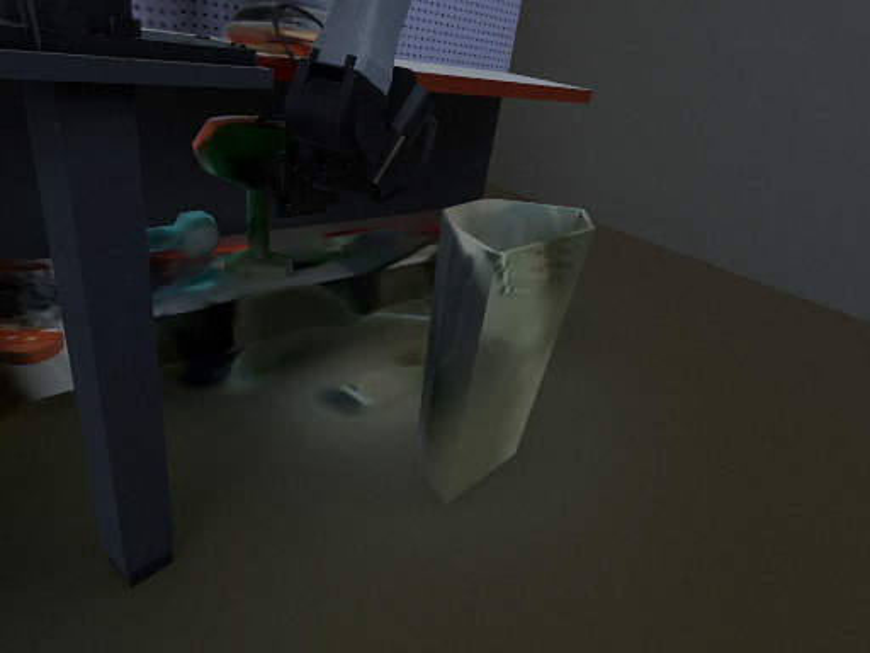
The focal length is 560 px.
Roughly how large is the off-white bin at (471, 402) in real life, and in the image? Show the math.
Actual span ≈ 31.6 cm
Edges: (489, 472), (520, 202)
Apparent span = sqrt((520 - 489)^2 + (472 - 202)^2) = 272 px
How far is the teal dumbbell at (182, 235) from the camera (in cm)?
86.0
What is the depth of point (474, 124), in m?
1.340
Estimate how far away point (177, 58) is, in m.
0.322
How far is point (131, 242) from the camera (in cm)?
35.7
